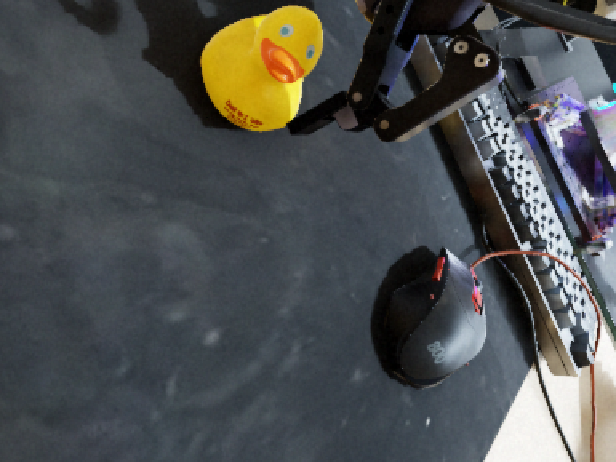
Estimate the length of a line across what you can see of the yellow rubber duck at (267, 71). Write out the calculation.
True span ≈ 6.3 cm
Edges: (206, 90), (319, 56)
Span in pixels = √((319 − 206)² + (90 − 56)²) = 118 px
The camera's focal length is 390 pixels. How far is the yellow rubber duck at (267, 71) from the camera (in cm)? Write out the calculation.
Depth = focal length × true span ÷ span in pixels = 390 × 6.3 ÷ 118 = 20.8 cm
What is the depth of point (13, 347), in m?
0.122
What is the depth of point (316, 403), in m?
0.208
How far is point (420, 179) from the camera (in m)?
0.340
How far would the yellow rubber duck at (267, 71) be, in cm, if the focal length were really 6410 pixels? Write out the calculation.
Depth = focal length × true span ÷ span in pixels = 6410 × 6.3 ÷ 118 = 342.2 cm
